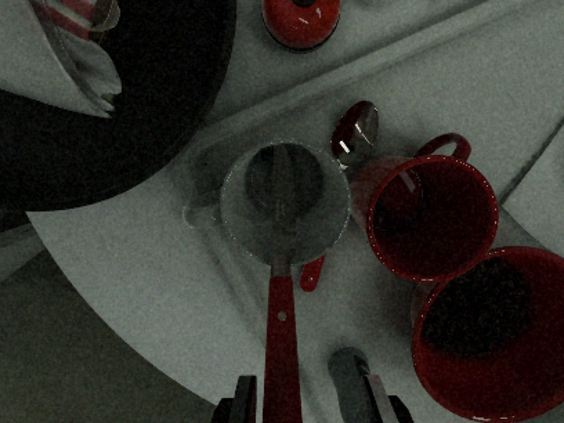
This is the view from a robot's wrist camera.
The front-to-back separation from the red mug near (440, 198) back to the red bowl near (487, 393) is 4.4 centimetres.
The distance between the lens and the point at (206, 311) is 29.7 centimetres.
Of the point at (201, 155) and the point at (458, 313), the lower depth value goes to the point at (201, 155).
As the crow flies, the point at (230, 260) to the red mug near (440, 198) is 19.9 centimetres.
